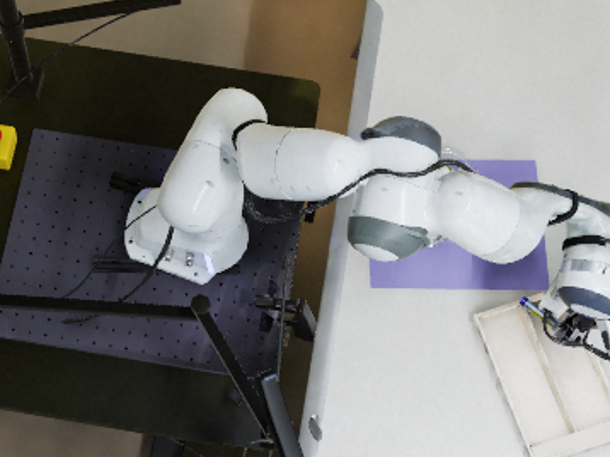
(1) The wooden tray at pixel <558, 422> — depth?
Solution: 2.59 meters
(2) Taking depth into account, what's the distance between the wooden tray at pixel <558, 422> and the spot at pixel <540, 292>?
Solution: 0.24 meters
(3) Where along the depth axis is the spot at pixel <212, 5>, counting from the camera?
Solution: 3.65 meters
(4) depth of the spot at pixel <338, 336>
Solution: 2.62 meters
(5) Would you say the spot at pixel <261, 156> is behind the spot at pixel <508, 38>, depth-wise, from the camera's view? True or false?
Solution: false
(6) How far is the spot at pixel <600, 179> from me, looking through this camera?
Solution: 2.76 meters
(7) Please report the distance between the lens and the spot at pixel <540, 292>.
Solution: 2.68 meters
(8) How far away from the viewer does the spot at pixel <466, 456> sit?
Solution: 2.56 meters
